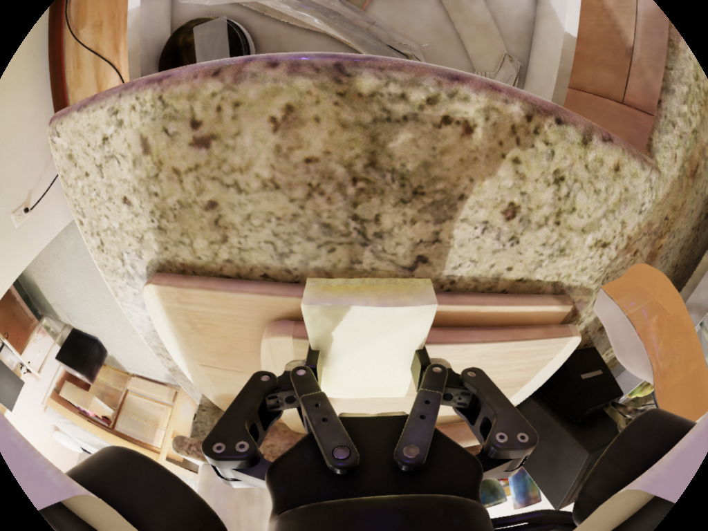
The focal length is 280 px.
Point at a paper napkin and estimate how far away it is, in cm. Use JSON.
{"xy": [489, 57], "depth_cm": 19.5}
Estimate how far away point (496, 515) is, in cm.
93.0
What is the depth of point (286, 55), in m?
0.118
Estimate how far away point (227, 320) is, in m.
0.224
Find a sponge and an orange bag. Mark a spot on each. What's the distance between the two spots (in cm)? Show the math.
Sponge: pixel (360, 347), depth ≈ 15.6 cm
Orange bag: pixel (652, 325), depth ≈ 14.3 cm
Offset in the image plane ≈ 27.5 cm
Depth offset = 15.6 - 14.3 = 1.3 cm
Distance = √(offset in the image plane² + depth offset²) = √(27.5² + 1.3²) = 27.5 cm
